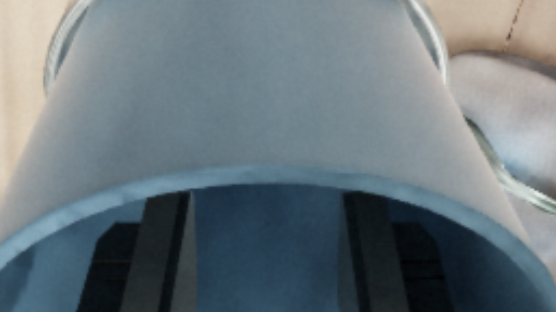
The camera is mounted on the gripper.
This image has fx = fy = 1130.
farther from viewpoint the spot at pixel 416,230 vs the spot at pixel 295,239	the spot at pixel 295,239
farther from viewpoint the spot at pixel 249,235 vs the spot at pixel 57,163	the spot at pixel 249,235
farther from viewpoint the spot at pixel 533,267 vs the spot at pixel 63,40	the spot at pixel 63,40
the spot at pixel 496,193 camera depth	0.14 metres
